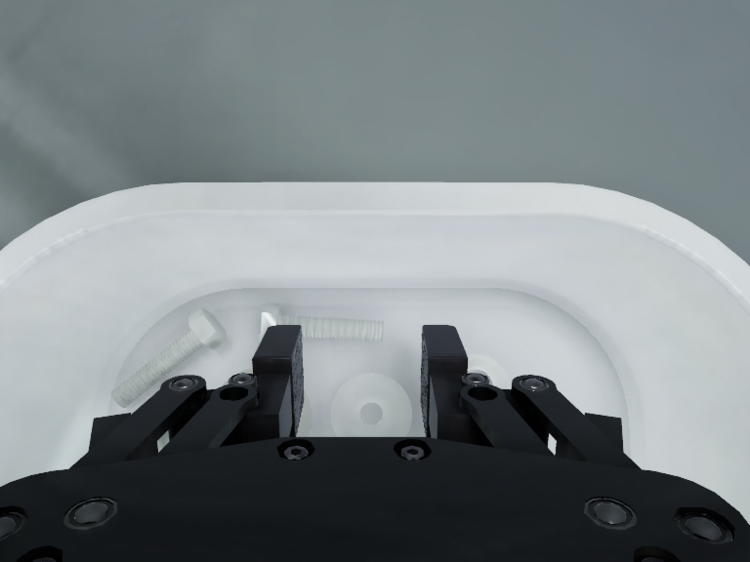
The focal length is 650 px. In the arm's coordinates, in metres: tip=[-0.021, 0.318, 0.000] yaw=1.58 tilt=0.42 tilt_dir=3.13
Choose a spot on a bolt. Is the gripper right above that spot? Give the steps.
Bolt: pixel (370, 332)
Going straight down, the gripper lands at: (362, 362)
Offset right in the picture: about 0.002 m
Offset up in the picture: about 0.008 m
Picture right, in the arm's axes = (cos(yaw), sin(yaw)) = (cos(1.58), sin(1.58)) = (-0.009, 1.000)
Picture up, in the arm's axes = (-sin(yaw), cos(yaw)) = (-1.000, -0.009)
Move = offset right * picture right + offset up * picture up = 0.002 * (-0.009, 1.000) + 0.008 * (-1.000, -0.009) = (-0.008, 0.002) m
Goal = tip + move = (-0.021, 0.318) + (-0.008, 0.002) = (-0.029, 0.320) m
Length of the move = sqrt((-0.008)^2 + 0.002^2) = 0.008 m
Lined up (within 0.02 m)? 0.008 < 0.02, so yes
